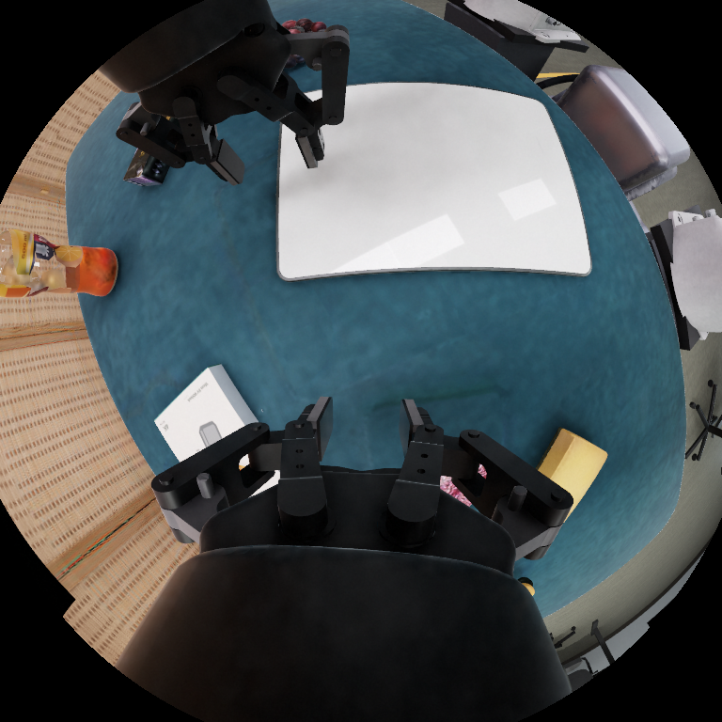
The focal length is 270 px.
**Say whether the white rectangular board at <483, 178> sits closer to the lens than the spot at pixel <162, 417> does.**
Yes

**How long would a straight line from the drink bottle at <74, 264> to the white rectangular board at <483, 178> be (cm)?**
43.7 cm

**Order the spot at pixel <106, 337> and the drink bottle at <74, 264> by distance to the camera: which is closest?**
The drink bottle at <74, 264>

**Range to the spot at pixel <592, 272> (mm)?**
191 mm

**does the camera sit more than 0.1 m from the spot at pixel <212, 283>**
Yes

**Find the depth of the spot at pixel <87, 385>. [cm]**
43.1 cm

